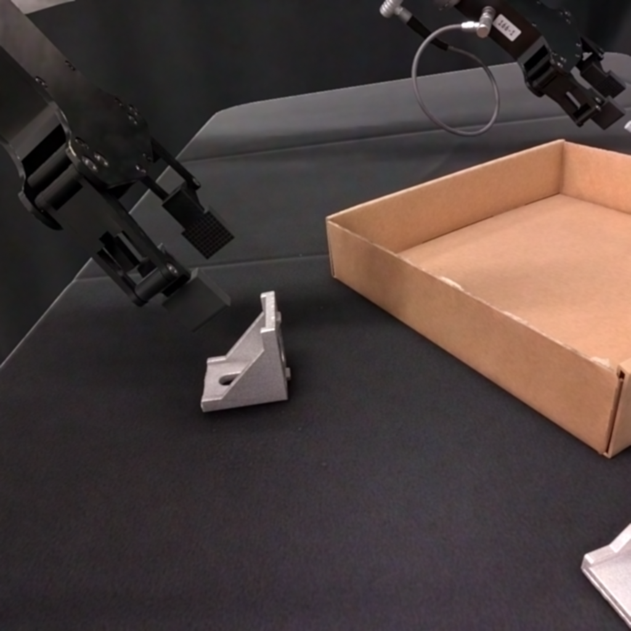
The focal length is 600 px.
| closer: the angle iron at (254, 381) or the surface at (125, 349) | angle iron at (254, 381) |
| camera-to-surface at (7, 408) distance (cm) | 30.1 |
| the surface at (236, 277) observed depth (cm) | 39.8 |
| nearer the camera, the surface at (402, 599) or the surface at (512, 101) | surface at (402, 599) |
